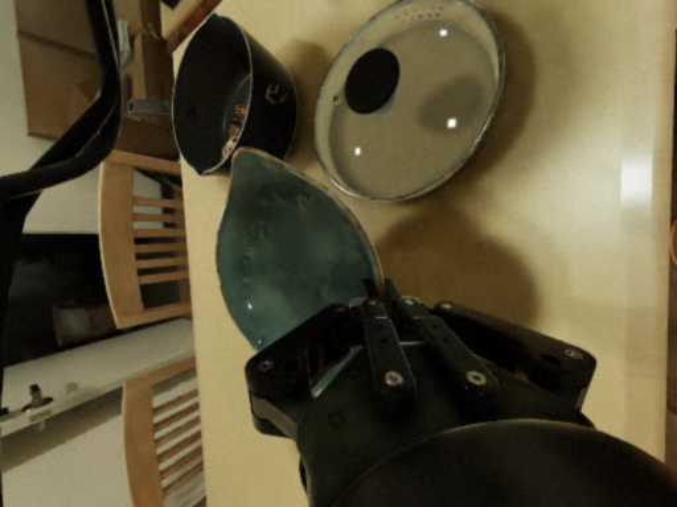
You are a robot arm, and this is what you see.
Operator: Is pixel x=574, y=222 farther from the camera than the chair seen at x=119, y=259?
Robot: No.
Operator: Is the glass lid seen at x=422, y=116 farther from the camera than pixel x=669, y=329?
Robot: No.
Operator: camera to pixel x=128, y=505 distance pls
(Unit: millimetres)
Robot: It's 756 mm away.
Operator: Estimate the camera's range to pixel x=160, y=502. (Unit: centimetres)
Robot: 62.9 cm from the camera.
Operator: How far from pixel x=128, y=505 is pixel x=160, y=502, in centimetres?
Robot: Just about 28.9 cm.
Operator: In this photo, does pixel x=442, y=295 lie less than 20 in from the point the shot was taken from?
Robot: Yes.
